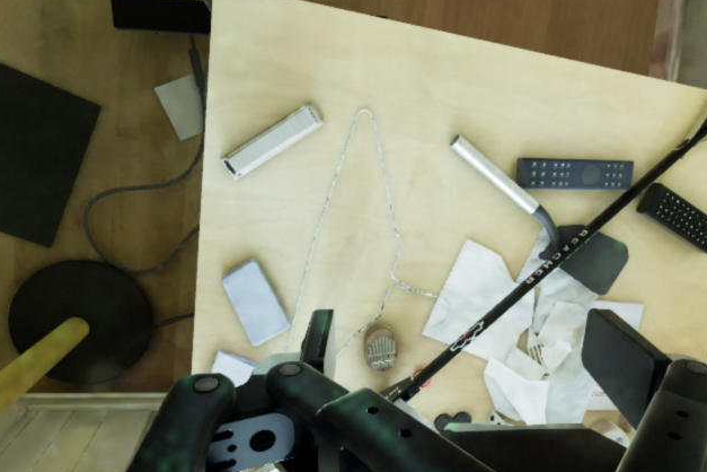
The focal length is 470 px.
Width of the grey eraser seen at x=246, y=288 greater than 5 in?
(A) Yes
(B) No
B
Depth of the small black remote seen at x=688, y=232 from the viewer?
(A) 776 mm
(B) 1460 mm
A
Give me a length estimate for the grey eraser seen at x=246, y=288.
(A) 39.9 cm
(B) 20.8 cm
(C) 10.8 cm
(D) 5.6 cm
C
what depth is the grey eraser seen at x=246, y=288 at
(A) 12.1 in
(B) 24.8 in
B
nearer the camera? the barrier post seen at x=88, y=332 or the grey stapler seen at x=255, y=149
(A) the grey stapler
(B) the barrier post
A
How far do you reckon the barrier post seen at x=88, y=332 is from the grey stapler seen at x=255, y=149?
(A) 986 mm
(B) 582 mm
A
